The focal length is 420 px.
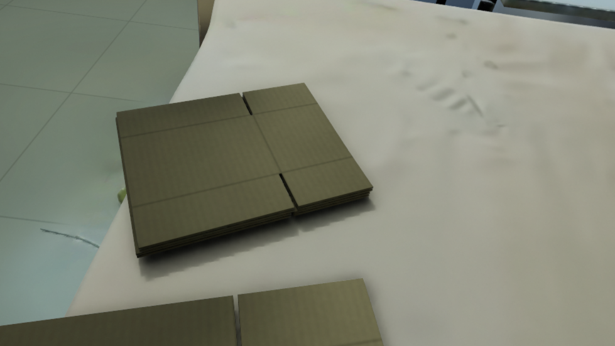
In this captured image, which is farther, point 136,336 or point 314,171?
point 314,171

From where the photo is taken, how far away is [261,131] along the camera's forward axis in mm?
428

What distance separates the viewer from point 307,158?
1.337 ft

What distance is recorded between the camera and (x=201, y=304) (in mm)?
304

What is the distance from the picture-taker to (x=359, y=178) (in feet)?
1.298

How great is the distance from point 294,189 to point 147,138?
154mm

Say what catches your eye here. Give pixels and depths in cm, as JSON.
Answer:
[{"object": "flat cardboard blank", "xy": [207, 167], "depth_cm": 38.7}]

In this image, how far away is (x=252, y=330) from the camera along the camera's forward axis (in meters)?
0.294

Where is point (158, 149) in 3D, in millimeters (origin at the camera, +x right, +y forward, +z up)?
(-142, 397, 23)

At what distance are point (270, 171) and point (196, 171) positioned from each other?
0.223ft

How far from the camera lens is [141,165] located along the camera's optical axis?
1.251 feet

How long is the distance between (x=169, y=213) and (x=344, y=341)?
173 millimetres

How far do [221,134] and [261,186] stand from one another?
0.081 meters

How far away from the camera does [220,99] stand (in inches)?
18.05

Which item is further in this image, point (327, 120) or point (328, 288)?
point (327, 120)

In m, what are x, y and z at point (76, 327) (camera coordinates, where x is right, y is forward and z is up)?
(-0.157, 0.285, -0.105)

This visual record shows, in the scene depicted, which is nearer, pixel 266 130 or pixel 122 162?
pixel 122 162

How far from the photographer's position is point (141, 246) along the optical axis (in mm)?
323
